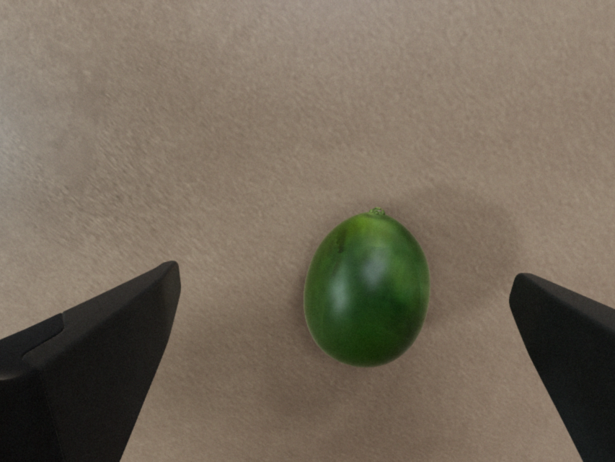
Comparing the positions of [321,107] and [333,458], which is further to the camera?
[333,458]

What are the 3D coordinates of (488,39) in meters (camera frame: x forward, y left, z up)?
(0.193, -0.080, 0.085)

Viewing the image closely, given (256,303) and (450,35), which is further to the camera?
(256,303)

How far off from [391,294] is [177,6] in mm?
156

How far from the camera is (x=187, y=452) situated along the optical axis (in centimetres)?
29.2

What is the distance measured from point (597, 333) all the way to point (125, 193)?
0.209m

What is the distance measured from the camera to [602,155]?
0.212 metres

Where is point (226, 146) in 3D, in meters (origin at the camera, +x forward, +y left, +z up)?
(0.212, 0.040, 0.042)

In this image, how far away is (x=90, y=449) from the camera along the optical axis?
7.0cm

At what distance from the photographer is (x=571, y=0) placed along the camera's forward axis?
187mm

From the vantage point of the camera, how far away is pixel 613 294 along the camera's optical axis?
0.241 meters

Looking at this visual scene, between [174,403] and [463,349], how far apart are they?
0.183 metres

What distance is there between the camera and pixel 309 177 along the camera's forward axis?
21.7cm

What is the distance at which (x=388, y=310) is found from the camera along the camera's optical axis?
18.2 cm

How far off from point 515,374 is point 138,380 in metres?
0.246

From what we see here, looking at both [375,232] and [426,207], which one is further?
[426,207]

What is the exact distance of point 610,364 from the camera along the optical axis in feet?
0.246
